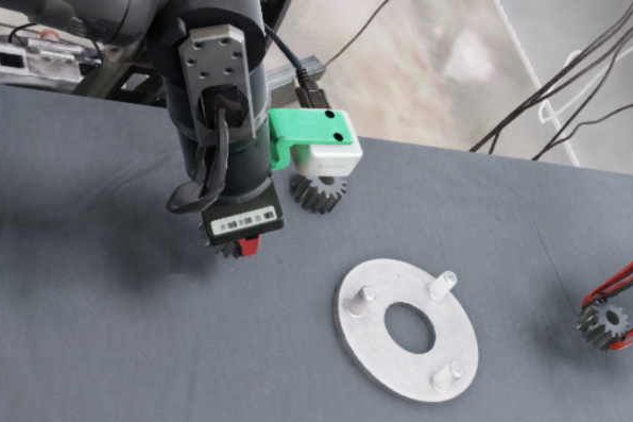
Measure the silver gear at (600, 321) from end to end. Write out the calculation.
Physical size ≈ 3.9 cm
Opposite edges: (588, 306), (615, 340)
Size in pixels = √((615 − 588)² + (340 − 306)²) = 43 px
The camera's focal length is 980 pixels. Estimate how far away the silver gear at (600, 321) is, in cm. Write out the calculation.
Distance = focal length × physical size / size in pixels = 980 × 3.9 / 43 = 88.9 cm
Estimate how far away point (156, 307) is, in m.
0.715
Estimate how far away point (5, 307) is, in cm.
65.5
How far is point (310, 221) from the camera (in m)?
0.846
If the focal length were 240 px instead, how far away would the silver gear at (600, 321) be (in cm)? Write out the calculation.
Distance = focal length × physical size / size in pixels = 240 × 3.9 / 43 = 21.8 cm
